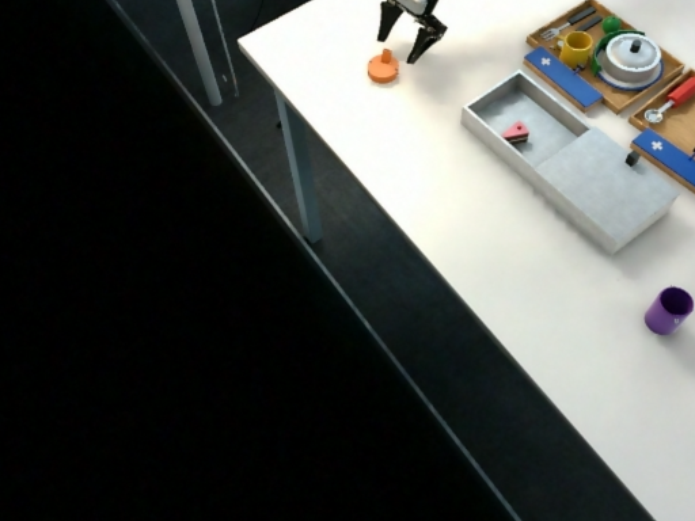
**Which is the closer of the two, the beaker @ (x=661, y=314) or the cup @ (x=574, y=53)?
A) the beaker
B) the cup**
A) the beaker

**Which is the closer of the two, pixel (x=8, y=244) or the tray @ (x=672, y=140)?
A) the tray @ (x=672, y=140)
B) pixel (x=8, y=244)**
A) the tray @ (x=672, y=140)

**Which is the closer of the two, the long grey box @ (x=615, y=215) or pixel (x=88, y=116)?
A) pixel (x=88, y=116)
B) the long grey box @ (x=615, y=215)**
B) the long grey box @ (x=615, y=215)

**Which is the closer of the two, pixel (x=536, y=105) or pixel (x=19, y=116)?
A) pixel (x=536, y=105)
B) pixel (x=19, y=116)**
A) pixel (x=536, y=105)

